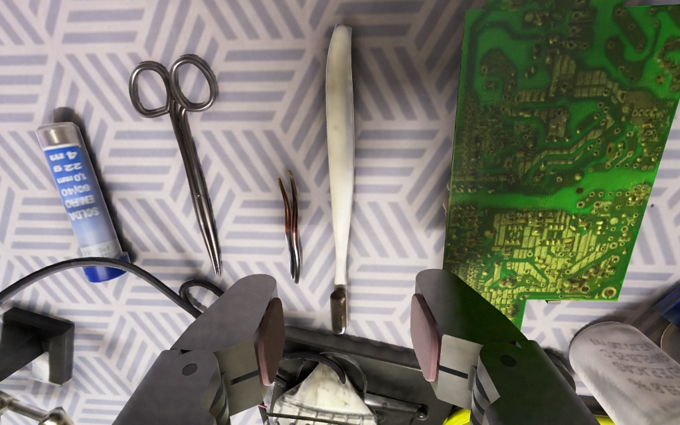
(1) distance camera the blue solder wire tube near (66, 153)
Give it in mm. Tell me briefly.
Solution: Approximately 212 mm.
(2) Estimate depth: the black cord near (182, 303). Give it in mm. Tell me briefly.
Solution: Roughly 226 mm from the viewpoint.
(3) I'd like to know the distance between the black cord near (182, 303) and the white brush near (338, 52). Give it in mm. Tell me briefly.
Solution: 187 mm
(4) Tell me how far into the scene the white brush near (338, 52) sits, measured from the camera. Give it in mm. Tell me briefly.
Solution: Close to 187 mm.
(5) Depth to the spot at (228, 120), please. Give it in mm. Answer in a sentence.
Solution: It's roughly 217 mm from the lens.
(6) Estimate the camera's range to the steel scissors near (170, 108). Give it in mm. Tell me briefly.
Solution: Estimated at 213 mm.
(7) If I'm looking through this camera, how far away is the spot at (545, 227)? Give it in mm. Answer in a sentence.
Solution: The camera is 182 mm from the spot at (545, 227).
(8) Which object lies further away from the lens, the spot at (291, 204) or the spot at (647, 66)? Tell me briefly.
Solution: the spot at (291, 204)
